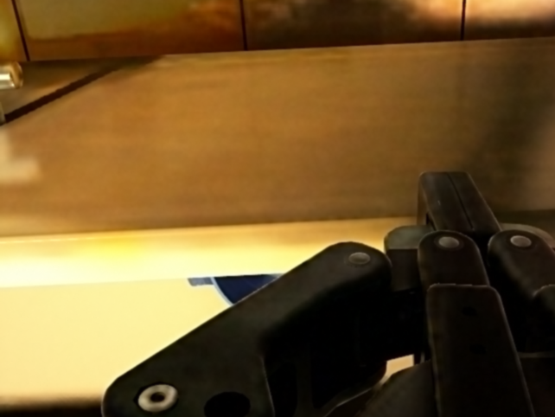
* **the spot at x=334, y=169 depth along approach from the jaw tips:** 6.3 cm
* **the spot at x=171, y=240 distance from fingertips:** 8.5 cm
* **the spot at x=334, y=169 offset from gripper (L/R):** left 2.6 cm
* **distance camera to the spot at x=360, y=78:** 33.0 cm
